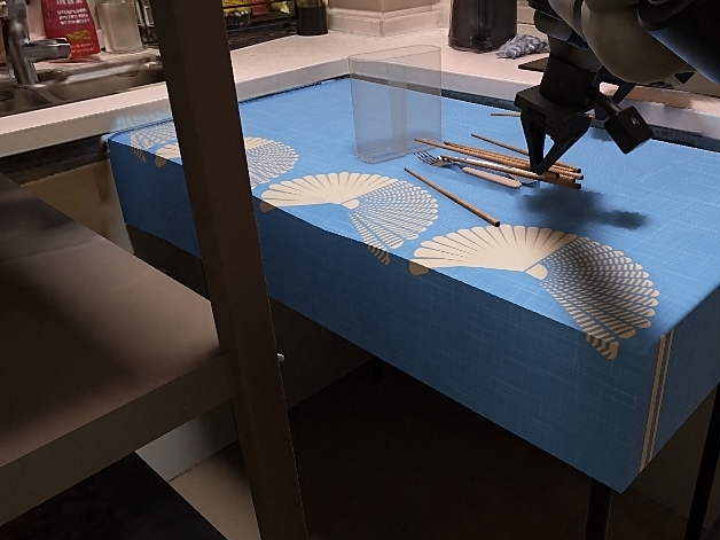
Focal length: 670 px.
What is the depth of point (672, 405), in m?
0.663
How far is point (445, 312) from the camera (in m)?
0.713
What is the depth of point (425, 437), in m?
1.576
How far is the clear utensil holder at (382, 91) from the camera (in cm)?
97.7
